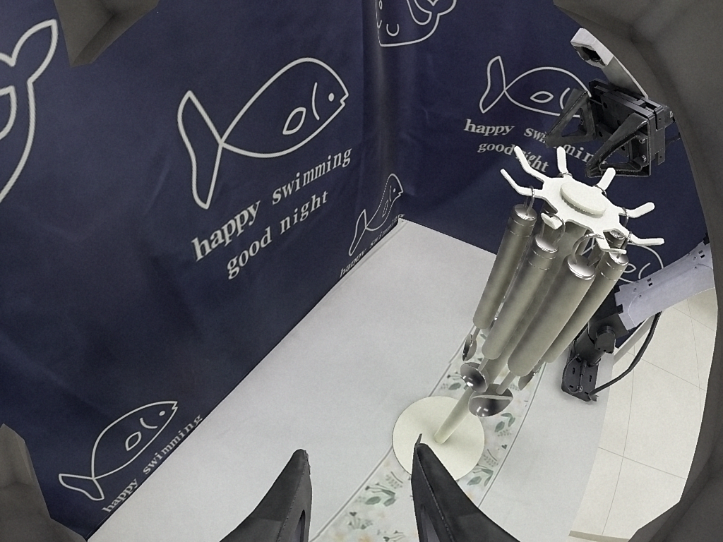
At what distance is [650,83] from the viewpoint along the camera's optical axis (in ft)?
0.029

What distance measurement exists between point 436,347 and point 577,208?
443 millimetres

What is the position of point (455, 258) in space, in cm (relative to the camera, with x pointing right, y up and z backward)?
(21.6, 2.9, -70.4)

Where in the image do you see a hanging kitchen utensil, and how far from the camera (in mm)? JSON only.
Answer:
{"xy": [520, 226], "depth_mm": 154}

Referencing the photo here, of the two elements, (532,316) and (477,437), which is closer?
(532,316)

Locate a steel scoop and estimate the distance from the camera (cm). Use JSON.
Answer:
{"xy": [561, 290], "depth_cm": 13.8}

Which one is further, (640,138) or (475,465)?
(475,465)

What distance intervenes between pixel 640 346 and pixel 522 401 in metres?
1.543

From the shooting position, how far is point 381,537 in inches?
12.68

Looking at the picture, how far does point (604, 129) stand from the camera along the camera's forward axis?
24.2cm

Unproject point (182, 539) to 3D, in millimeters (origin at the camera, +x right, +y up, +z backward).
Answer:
(-269, -404, -294)

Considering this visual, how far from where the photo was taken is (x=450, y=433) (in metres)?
0.378

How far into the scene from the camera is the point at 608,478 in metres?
0.826

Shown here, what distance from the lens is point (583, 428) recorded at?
40.1cm

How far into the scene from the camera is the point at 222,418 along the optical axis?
1.476ft

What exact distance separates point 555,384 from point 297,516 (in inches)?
22.22

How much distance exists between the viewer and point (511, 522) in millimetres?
316

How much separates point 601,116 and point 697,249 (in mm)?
281

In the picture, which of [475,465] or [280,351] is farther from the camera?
[280,351]
